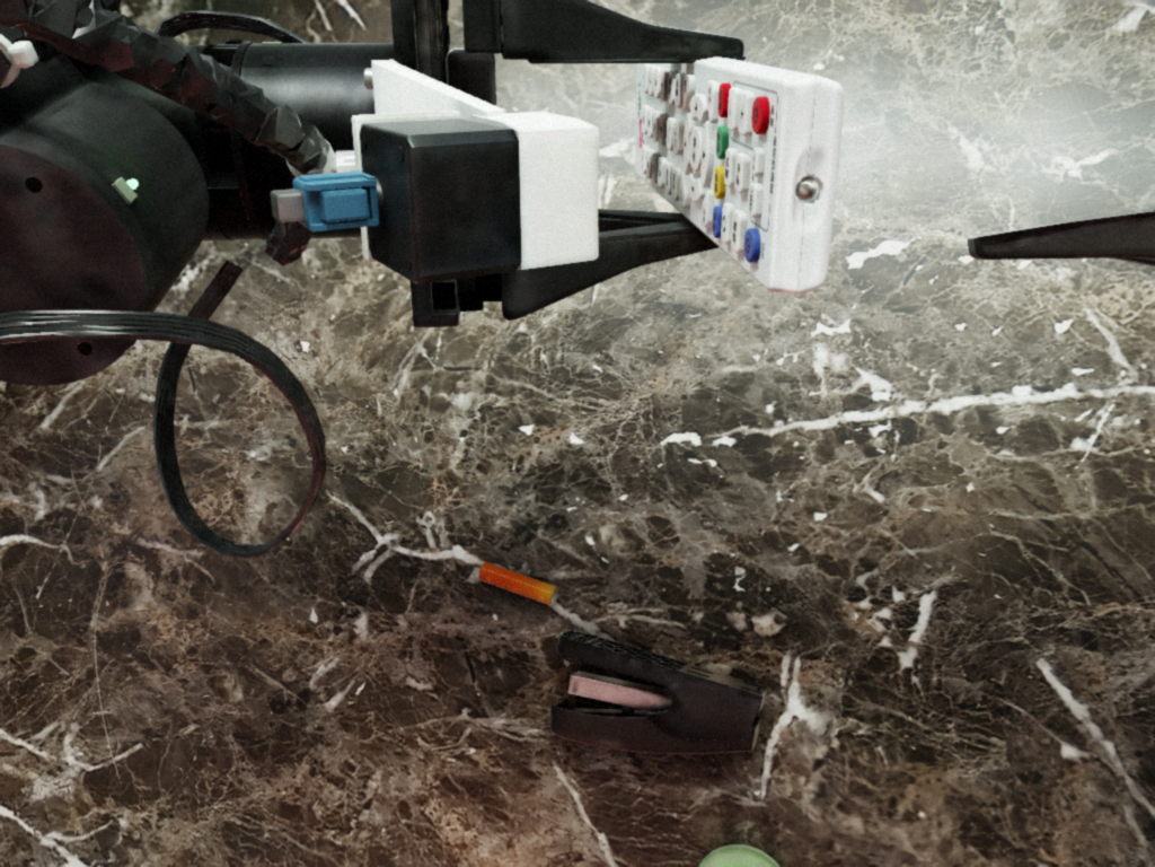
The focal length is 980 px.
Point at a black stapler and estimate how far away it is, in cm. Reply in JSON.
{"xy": [643, 720], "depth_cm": 46.6}
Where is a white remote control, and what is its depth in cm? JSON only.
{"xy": [759, 132], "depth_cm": 22.4}
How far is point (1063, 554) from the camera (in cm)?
45.1
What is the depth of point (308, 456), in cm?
56.7
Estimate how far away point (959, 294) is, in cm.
47.8
